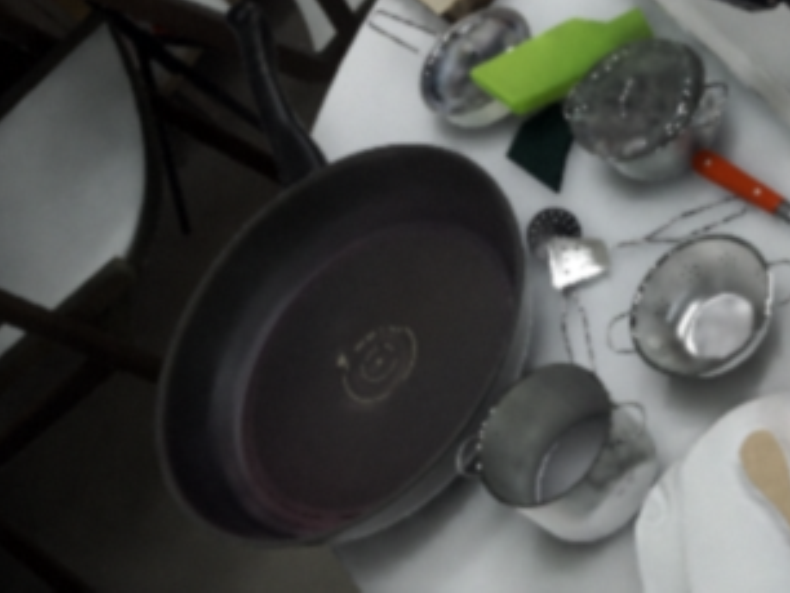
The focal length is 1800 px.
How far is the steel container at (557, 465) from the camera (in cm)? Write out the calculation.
Physical size ≈ 9.1 cm
Opposite edges: (524, 515), (609, 392)
Size in the image = √((609 - 524)² + (515 - 392)²) = 150 px
Depth = focal length × physical size / size in the image = 1800 × 9.1 / 150 = 109.2 cm
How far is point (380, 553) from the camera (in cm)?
119.6
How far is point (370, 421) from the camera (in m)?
1.255
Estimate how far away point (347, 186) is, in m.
1.347
